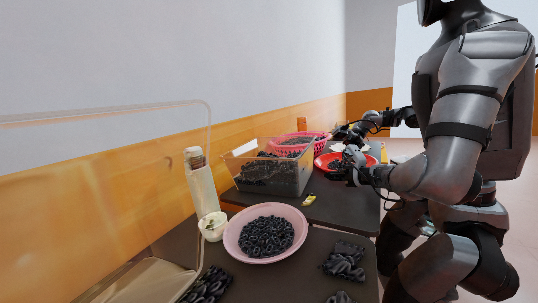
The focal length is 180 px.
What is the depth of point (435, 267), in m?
0.37
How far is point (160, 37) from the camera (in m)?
0.47
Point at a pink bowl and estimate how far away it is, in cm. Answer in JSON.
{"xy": [230, 227], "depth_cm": 43.7}
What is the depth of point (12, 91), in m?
0.28
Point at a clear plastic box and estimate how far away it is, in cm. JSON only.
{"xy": [61, 203], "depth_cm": 30.2}
